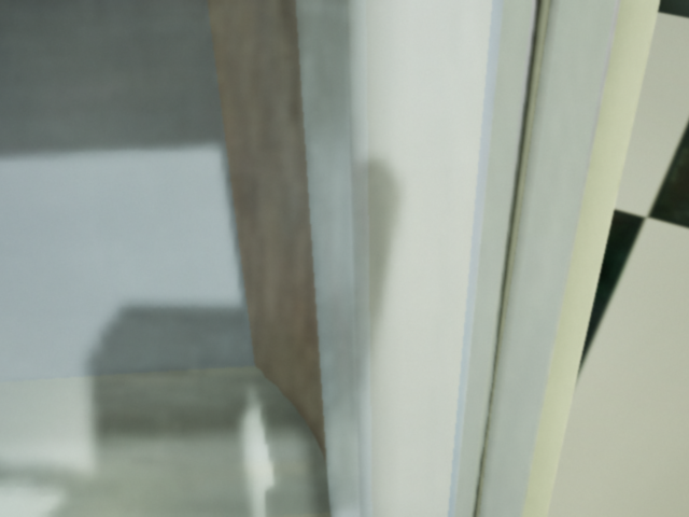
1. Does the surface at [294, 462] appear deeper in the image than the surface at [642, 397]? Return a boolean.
False
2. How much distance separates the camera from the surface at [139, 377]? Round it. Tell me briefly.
Roughly 25 cm.
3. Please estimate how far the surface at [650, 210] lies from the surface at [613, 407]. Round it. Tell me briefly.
Somewhere around 14 cm.
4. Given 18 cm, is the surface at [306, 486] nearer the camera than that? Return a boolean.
False
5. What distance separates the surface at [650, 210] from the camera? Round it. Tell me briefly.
52 cm.
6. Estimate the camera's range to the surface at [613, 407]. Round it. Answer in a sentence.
I'd say 42 cm.
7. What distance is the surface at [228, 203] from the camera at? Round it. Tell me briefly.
Approximately 21 cm.
